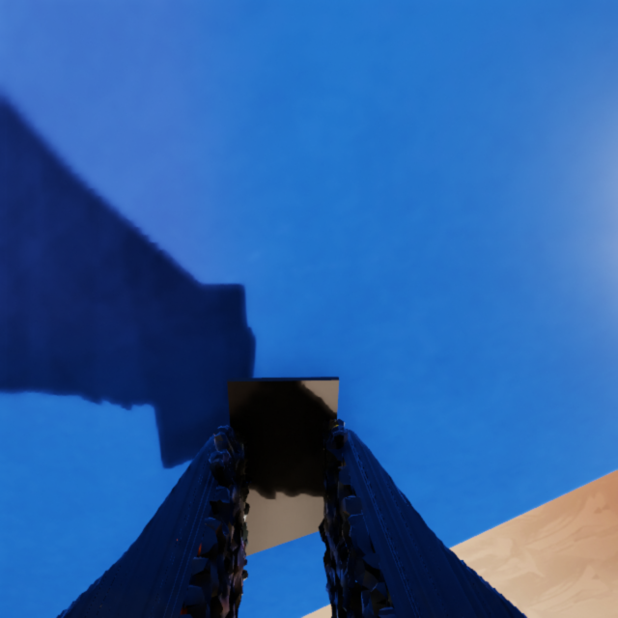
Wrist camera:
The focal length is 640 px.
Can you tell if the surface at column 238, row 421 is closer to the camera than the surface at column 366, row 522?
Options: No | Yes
No
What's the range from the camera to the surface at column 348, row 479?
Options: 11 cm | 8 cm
8 cm
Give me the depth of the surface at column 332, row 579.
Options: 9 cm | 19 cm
9 cm
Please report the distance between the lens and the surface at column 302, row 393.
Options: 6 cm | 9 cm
9 cm
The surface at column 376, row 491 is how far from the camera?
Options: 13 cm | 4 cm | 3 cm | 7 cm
7 cm
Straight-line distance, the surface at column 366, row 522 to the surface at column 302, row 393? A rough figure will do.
3 cm
